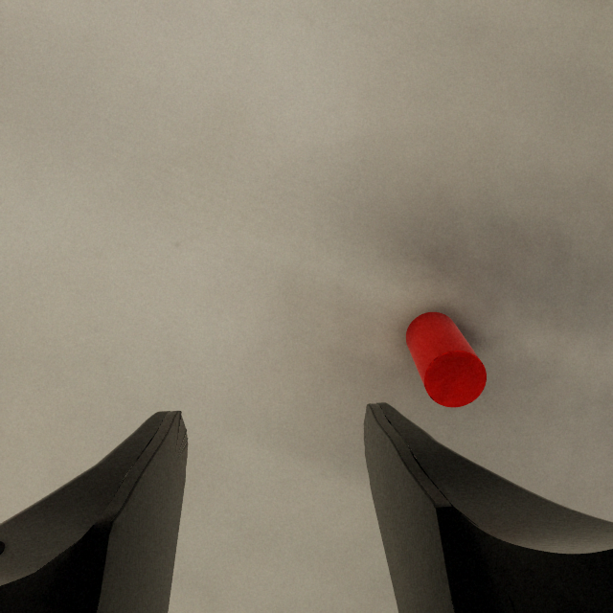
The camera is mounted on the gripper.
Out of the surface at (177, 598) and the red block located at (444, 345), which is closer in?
Going with the red block located at (444, 345).
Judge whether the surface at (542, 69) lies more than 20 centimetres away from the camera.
yes
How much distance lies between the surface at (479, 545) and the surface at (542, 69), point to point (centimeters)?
Roughly 23 centimetres.
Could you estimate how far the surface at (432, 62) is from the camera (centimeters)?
Maybe 25 centimetres.
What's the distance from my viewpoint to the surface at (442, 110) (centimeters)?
The camera is 25 centimetres from the surface at (442, 110).
